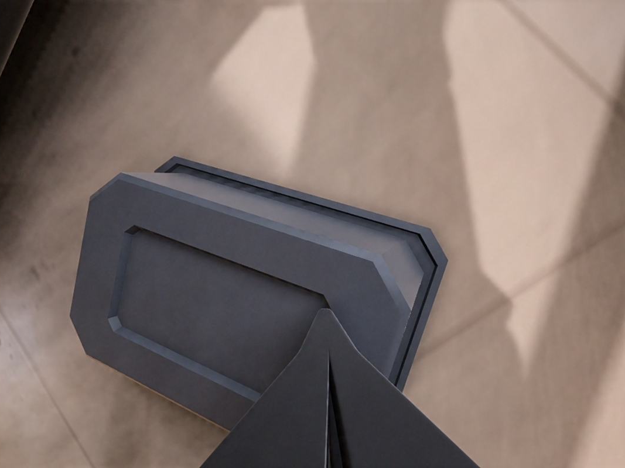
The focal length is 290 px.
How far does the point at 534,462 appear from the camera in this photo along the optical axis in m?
0.144

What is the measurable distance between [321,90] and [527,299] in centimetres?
15.3

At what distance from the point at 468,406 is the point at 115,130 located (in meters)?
0.279

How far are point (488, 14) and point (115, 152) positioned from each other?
9.41 inches

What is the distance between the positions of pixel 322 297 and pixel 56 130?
24.7 cm

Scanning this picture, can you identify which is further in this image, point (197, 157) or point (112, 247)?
point (197, 157)

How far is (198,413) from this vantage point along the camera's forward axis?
0.133 meters

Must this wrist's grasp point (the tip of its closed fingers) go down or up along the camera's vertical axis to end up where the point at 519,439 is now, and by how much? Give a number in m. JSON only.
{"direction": "down", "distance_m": 0.071}

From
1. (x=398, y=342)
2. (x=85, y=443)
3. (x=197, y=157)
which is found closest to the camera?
(x=398, y=342)

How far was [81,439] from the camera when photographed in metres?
0.236

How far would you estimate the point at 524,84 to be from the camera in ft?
0.448

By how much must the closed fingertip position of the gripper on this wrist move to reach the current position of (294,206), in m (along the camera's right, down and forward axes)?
(-0.015, -0.049, 0.056)

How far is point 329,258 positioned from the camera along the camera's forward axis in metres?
0.111

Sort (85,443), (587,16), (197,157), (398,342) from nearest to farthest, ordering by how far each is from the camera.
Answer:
1. (398,342)
2. (587,16)
3. (197,157)
4. (85,443)

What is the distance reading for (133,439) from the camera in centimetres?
22.0

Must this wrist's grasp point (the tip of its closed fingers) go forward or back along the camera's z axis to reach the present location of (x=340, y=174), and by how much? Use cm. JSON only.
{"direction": "forward", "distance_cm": 5.3}

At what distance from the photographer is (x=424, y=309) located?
0.494 ft

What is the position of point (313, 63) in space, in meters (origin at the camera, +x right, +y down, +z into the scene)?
(0.001, -0.096, 0.166)

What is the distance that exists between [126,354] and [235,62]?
0.172 m

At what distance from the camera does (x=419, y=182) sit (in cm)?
15.3

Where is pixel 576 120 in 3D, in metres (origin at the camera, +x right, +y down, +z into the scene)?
(0.121, -0.052, 0.131)

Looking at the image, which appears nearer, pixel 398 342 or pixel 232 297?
pixel 398 342

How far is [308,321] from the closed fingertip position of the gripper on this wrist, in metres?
0.010

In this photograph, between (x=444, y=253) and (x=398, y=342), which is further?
(x=444, y=253)

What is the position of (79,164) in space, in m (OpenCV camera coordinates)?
(-0.171, -0.051, 0.221)

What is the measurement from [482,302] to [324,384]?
12.1cm

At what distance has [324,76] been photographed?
164 mm
